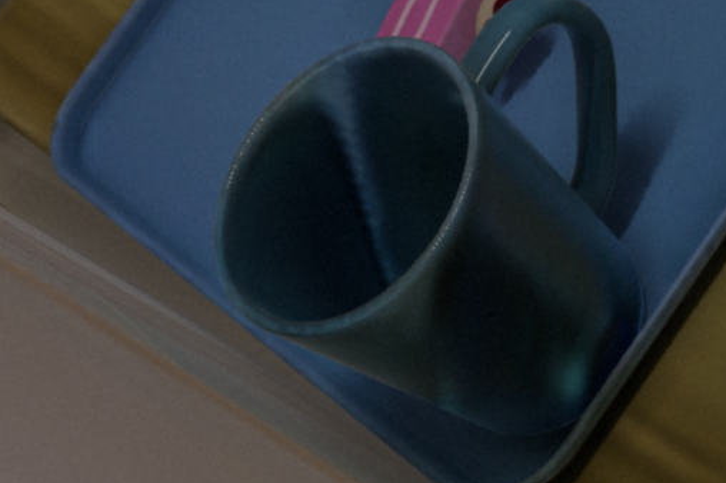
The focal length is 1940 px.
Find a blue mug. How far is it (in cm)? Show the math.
Location: (370, 259)
Endpoints: (401, 35), (444, 410)
Apparent size = √((444 − 401)² + (410 − 35)²) = 377 px
Physical size ≈ 10.2 cm
Distance = focal length × physical size / apparent size = 1940 × 10.2 / 377 = 52.5 cm
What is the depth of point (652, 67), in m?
0.594
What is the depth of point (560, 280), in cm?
51.1
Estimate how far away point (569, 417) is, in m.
0.543
